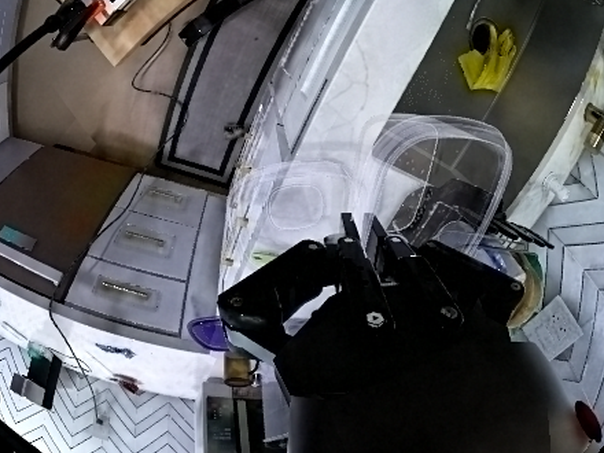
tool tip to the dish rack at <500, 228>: 9.0 in
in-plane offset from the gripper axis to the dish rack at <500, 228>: 8.2 in right, 1.7 in down
